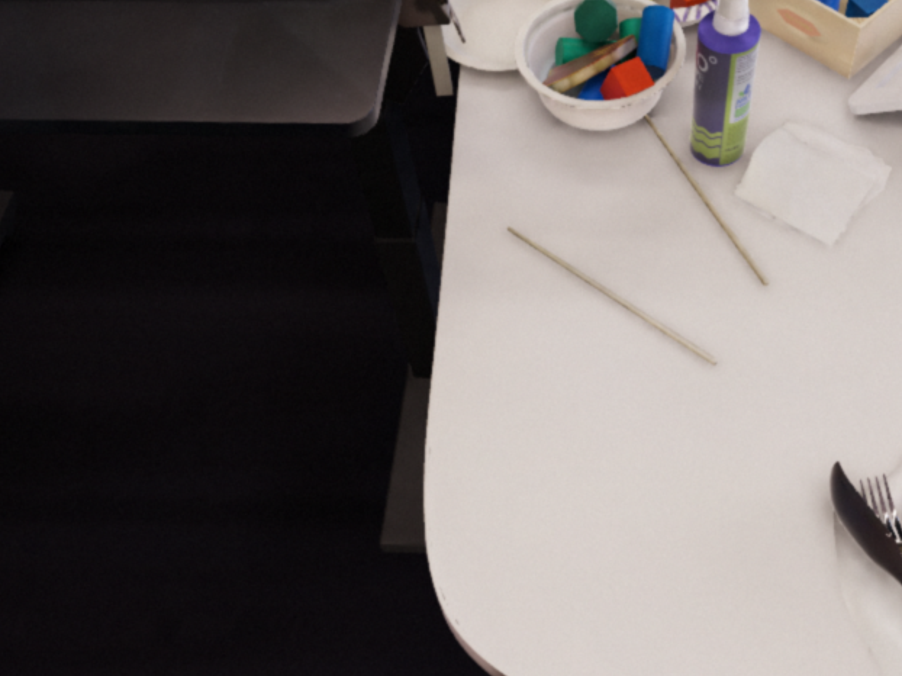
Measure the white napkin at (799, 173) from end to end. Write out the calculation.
True size: about 10.4 cm
Edges: (755, 150), (862, 207)
Apparent size = sqrt((862 - 755)^2 + (207 - 150)^2) = 121 px
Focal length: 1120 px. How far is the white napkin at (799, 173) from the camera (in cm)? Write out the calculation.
Distance from the camera = focal length * true size / apparent size = 1120 * 10.4 / 121 = 96.3 cm
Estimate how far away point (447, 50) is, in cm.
106.6
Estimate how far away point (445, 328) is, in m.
0.90
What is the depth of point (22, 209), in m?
1.98
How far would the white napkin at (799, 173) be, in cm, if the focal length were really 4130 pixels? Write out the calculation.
Distance from the camera = focal length * true size / apparent size = 4130 * 10.4 / 121 = 355.0 cm
